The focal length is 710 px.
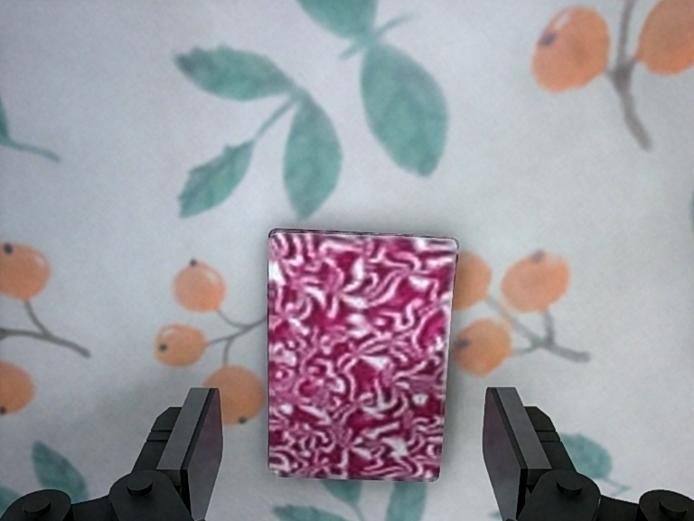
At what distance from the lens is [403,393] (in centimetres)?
22.8

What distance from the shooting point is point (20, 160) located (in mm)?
208

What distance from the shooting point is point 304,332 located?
0.220 metres

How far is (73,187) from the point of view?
21.1 cm

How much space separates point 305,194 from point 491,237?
0.189 feet

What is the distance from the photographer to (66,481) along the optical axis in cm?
24.7

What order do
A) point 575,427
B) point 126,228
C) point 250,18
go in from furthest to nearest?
1. point 575,427
2. point 126,228
3. point 250,18

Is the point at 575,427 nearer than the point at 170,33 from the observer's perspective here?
No

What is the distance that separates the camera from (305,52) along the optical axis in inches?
7.75

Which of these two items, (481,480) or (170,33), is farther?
(481,480)

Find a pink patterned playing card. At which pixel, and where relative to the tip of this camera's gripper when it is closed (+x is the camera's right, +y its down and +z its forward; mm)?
(351, 395), offset (0, 2, 40)

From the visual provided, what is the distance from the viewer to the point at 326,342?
22.1 centimetres

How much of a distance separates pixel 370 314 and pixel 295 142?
57 millimetres

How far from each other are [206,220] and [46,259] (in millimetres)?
52

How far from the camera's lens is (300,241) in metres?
0.209

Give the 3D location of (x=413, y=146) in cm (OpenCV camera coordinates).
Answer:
(1.9, -3.3, 20.6)

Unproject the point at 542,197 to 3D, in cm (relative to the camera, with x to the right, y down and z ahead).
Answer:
(5.8, -1.9, 21.1)

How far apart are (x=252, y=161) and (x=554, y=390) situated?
12.3cm
